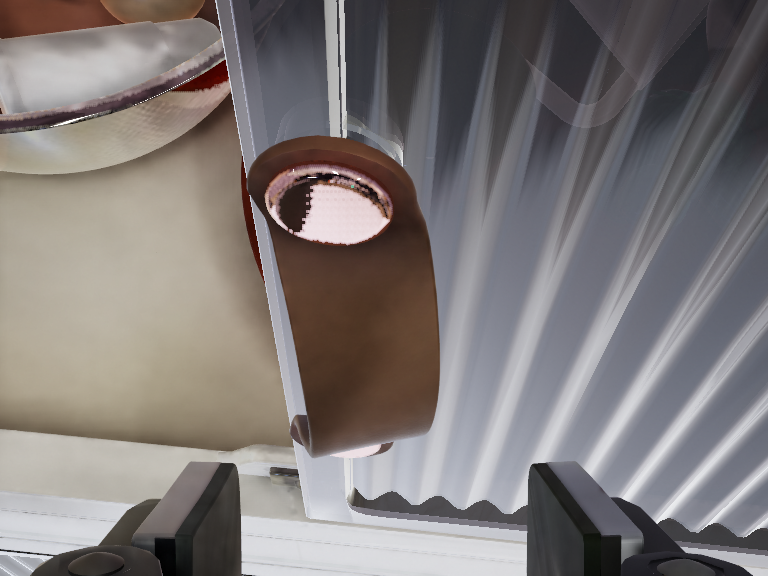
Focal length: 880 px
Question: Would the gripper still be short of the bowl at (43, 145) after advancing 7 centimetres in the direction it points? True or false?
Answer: True

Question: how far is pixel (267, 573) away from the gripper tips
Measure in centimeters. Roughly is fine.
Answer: Around 16 centimetres

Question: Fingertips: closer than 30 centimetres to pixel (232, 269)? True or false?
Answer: True

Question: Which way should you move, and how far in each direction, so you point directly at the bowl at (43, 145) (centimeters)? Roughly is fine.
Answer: 11 centimetres to the left, 7 centimetres up

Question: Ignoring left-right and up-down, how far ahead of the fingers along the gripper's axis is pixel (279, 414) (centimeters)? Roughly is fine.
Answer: Around 15 centimetres

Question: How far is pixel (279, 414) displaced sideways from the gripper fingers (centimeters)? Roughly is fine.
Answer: 3 centimetres to the left

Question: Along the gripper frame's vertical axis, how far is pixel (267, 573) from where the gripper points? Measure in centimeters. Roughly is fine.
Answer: 6 centimetres down

